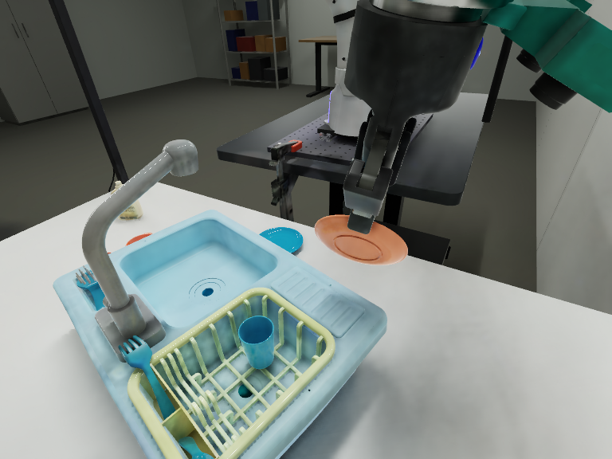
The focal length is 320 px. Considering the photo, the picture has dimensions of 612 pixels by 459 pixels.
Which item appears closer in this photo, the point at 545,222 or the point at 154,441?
the point at 154,441

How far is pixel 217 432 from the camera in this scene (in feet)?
1.089

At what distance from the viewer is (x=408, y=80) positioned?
17.7 cm

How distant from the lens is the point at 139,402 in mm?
295

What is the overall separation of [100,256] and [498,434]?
455 mm

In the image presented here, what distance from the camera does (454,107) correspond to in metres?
1.084

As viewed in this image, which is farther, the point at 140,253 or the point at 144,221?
the point at 144,221

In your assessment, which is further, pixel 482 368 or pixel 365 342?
pixel 482 368

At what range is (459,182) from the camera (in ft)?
2.026

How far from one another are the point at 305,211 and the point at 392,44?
1869 millimetres

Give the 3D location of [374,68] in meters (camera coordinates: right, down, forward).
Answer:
(0.039, -0.090, 0.181)

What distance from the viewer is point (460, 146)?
2.557ft

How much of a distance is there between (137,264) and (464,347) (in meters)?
0.505

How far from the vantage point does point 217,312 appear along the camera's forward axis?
379 mm

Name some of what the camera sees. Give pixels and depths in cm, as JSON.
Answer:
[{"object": "blue cup", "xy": [260, 346], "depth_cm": 35.3}, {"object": "blue toy fork", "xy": [134, 358], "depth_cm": 32.1}, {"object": "blue utensil", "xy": [197, 453], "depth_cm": 26.2}, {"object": "yellow dish rack", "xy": [180, 417], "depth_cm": 29.5}, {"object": "orange plate", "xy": [362, 250], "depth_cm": 33.7}]

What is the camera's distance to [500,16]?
0.160m

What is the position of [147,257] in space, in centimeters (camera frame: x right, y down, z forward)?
(-25.6, 4.6, 52.1)

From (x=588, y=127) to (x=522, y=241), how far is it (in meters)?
0.610
